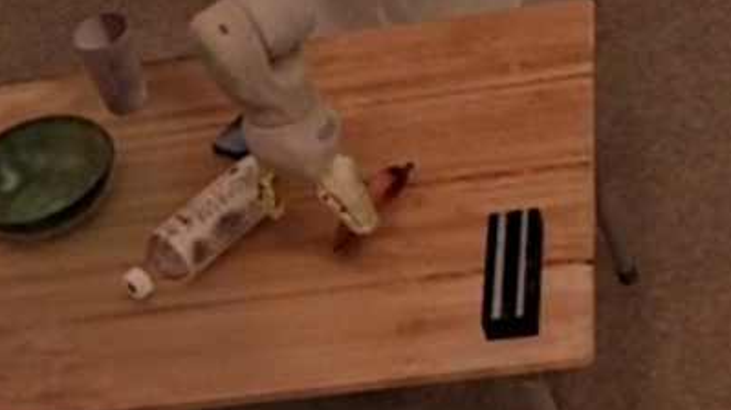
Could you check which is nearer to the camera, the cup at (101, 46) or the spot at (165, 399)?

The spot at (165, 399) is closer to the camera.

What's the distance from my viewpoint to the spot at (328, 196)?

The camera is 8.0 feet from the spot at (328, 196).

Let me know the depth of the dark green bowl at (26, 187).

Depth: 9.3 feet.

